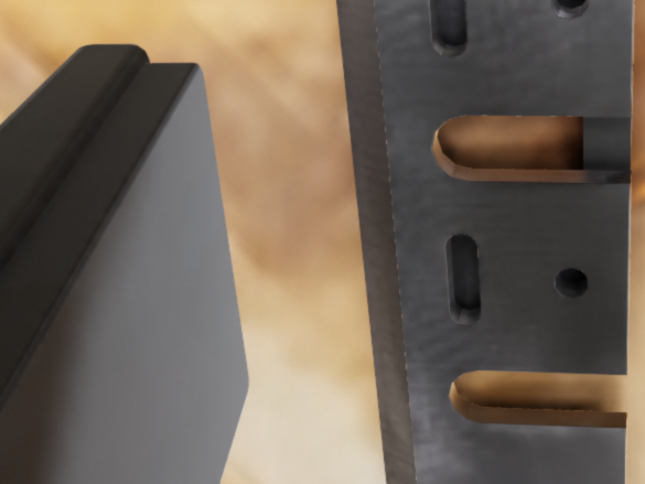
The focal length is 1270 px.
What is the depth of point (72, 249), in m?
0.052
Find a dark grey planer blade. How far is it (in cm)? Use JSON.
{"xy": [506, 305], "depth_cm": 12.4}
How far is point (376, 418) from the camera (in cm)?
13.7
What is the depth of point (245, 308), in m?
0.130
